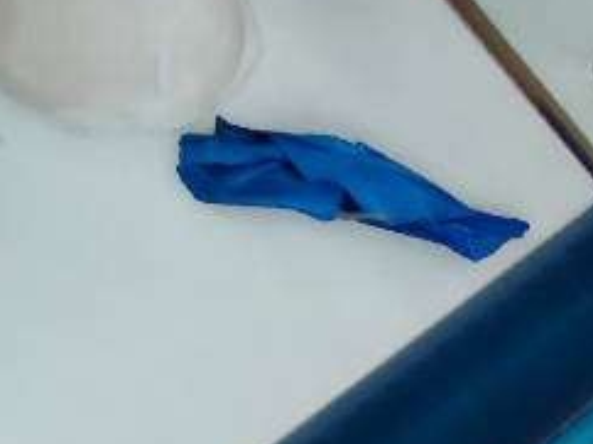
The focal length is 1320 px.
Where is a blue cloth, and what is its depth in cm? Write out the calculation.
Location: (314, 182)
Opposite edges: (179, 150), (529, 225)
Span in pixels = sqrt((529 - 179)^2 + (225 - 150)^2) = 358 px
Real span: about 22.1 cm
Distance from the camera = focal length * real span / span in pixels = 1320 * 22.1 / 358 = 81.5 cm
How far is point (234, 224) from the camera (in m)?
0.81
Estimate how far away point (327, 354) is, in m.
0.79
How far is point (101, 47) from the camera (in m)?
0.78
